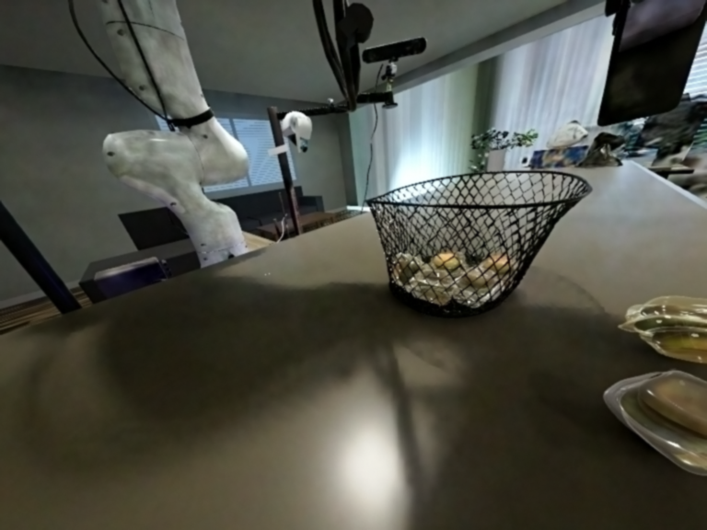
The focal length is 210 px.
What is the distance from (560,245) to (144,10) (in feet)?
2.352

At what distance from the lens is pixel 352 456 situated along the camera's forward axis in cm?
11.1

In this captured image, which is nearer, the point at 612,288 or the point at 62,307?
the point at 612,288

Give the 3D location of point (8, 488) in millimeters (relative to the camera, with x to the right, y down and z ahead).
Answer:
(-186, 120, 115)

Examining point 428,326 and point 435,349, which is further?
point 428,326

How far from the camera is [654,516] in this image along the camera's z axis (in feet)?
0.273

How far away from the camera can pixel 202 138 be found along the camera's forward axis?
43.7 centimetres

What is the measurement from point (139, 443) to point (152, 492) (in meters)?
0.036

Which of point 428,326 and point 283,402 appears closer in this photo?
point 283,402

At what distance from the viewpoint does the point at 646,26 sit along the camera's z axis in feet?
0.247

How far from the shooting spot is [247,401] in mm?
145

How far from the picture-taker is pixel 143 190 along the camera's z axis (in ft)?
1.332

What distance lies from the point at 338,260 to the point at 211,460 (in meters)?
0.264

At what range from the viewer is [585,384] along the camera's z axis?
0.429 feet

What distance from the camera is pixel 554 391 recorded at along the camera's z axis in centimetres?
12.9

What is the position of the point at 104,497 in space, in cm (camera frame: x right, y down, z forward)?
(-12.5, 11.7, 10.7)
